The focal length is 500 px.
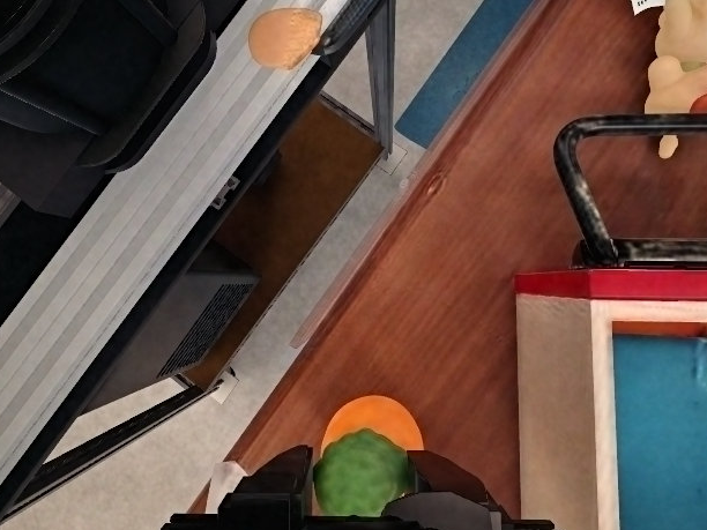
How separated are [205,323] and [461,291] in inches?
17.62

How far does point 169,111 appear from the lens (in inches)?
8.73

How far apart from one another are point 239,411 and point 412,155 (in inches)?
21.69

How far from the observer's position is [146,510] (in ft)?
2.95

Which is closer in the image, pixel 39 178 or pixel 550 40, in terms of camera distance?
pixel 39 178

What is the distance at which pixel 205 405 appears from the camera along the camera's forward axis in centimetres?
89.9

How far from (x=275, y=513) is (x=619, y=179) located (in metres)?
0.20

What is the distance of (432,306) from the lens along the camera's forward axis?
0.748 feet

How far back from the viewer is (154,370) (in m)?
0.55

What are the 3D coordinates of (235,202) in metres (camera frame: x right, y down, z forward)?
(-0.064, -0.034, 0.269)

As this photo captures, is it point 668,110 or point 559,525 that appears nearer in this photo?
point 559,525

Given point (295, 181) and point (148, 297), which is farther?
point (295, 181)

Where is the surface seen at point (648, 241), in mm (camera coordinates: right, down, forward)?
(107, -9, 180)

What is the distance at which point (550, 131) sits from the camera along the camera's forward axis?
227 mm

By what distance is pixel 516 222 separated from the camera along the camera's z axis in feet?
0.74

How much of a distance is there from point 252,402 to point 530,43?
79.3 centimetres

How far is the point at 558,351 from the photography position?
0.17 metres
